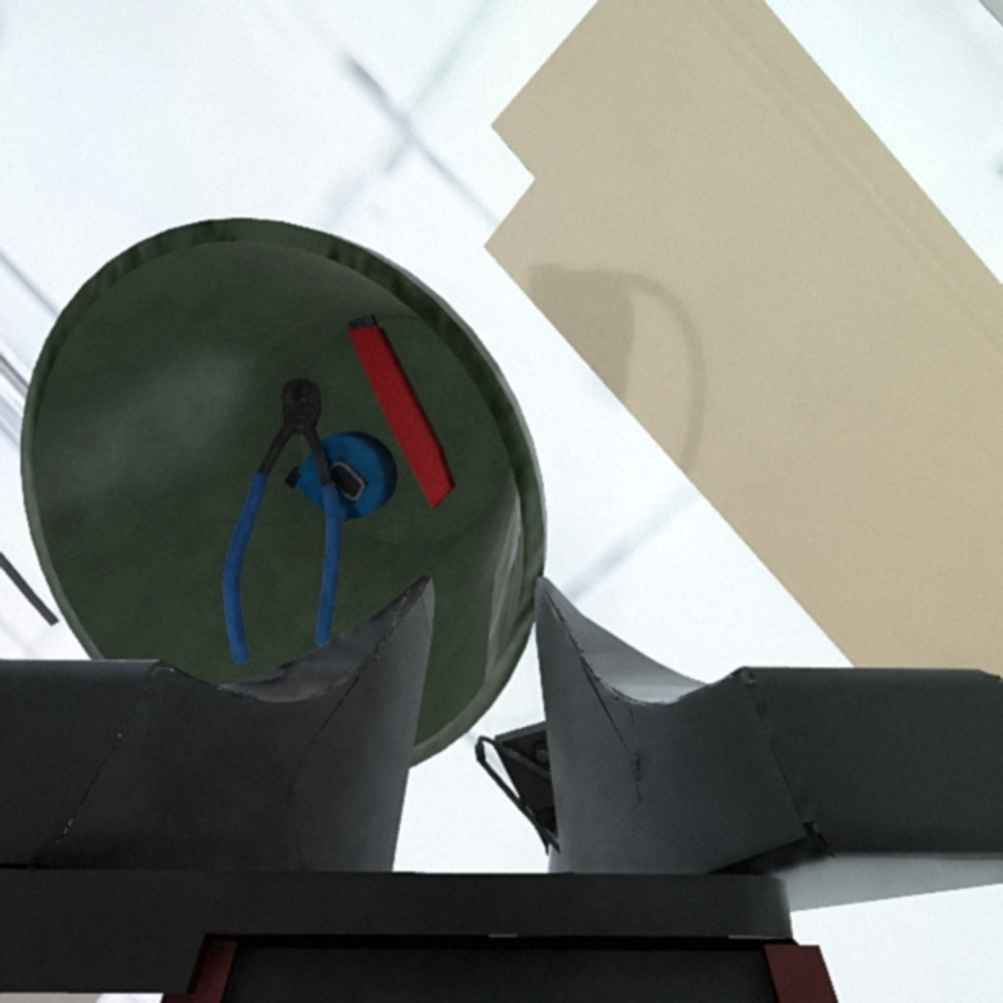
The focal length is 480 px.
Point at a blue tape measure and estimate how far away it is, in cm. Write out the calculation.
Pixel: (353, 480)
Opposite edges: (352, 431), (374, 512)
Apparent size = sqrt((374 - 352)**2 + (512 - 431)**2) = 84 px
True size ~ 6.0 cm
Depth = focal length * true size / apparent size = 480 * 6.0 / 84 = 34.3 cm
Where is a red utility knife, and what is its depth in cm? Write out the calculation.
Pixel: (391, 383)
Opposite edges: (357, 318), (446, 496)
Apparent size = sqrt((446 - 357)**2 + (496 - 318)**2) = 199 px
True size ~ 14.0 cm
Depth = focal length * true size / apparent size = 480 * 14.0 / 199 = 33.8 cm
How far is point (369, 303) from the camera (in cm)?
30.0
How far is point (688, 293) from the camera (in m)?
0.303
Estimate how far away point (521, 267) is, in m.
0.319
